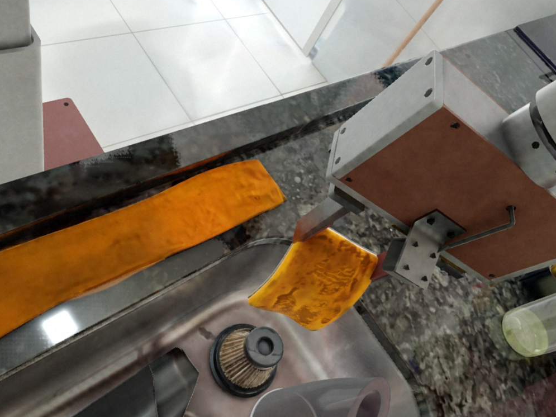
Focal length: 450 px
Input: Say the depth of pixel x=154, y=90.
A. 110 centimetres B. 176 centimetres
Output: B
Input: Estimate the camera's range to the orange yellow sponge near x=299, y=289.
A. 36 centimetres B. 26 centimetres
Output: A
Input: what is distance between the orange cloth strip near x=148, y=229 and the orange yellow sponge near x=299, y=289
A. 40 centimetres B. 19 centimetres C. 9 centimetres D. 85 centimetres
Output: B
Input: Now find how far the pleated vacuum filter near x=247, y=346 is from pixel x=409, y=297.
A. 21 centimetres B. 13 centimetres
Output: A
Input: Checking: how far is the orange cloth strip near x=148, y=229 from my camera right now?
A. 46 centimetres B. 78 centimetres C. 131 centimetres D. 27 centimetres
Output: A
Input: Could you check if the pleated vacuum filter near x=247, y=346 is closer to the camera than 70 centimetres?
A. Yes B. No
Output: A
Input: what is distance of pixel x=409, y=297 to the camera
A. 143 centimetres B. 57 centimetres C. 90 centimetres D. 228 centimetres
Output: B
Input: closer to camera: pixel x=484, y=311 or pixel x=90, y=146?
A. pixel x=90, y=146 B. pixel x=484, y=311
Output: B
